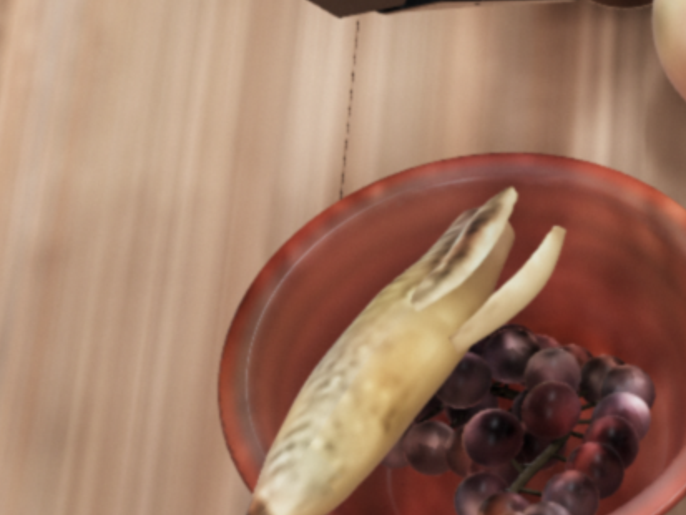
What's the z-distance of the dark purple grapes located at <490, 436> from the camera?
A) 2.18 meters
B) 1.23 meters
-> B
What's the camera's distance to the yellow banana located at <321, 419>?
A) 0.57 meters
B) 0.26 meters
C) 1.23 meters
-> C
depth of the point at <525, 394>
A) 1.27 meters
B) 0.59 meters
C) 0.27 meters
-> A
